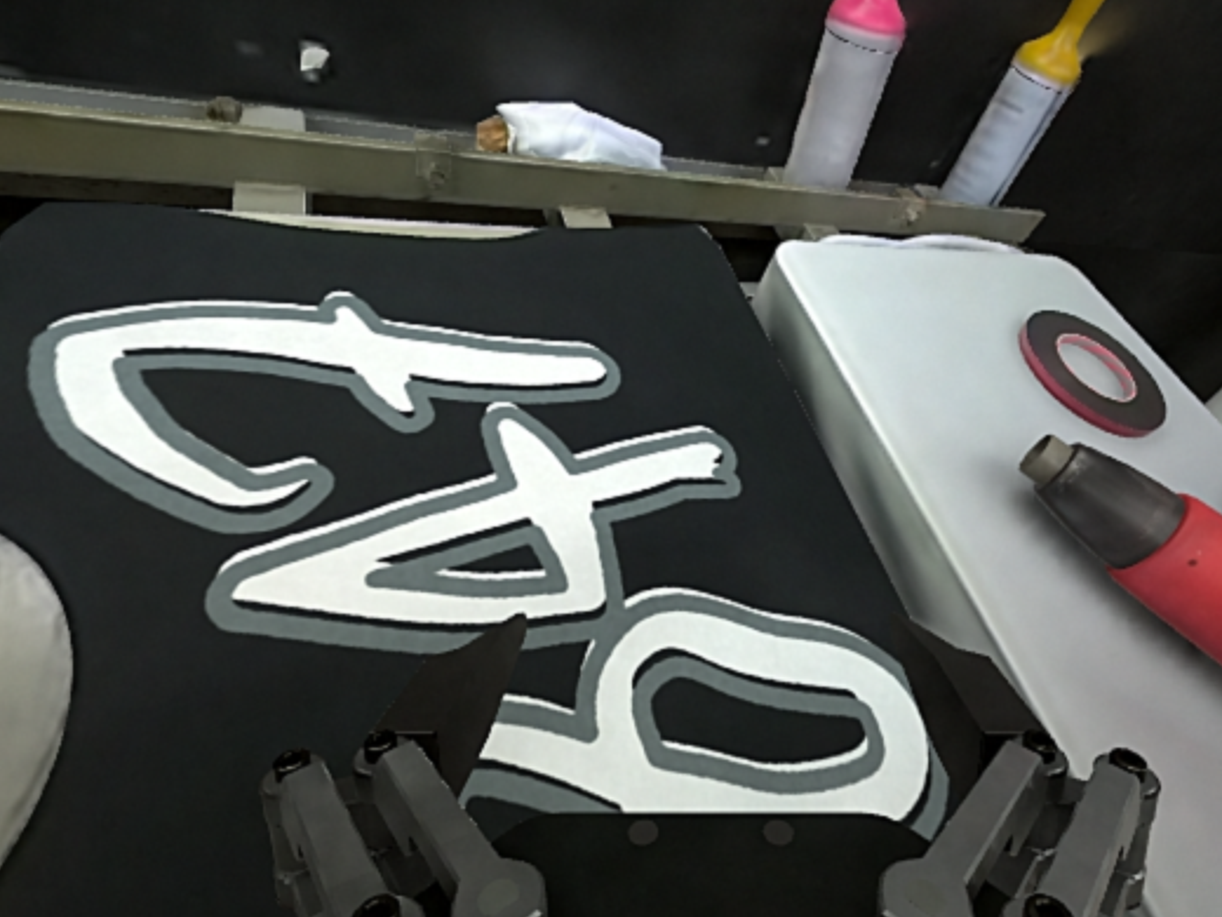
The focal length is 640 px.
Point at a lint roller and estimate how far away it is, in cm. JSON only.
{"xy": [1006, 121], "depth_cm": 66.6}
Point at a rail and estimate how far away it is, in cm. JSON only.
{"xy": [372, 175], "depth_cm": 44.4}
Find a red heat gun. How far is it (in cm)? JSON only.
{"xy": [1129, 525], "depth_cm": 38.4}
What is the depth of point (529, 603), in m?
0.290
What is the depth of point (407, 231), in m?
0.412
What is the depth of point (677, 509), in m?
0.347
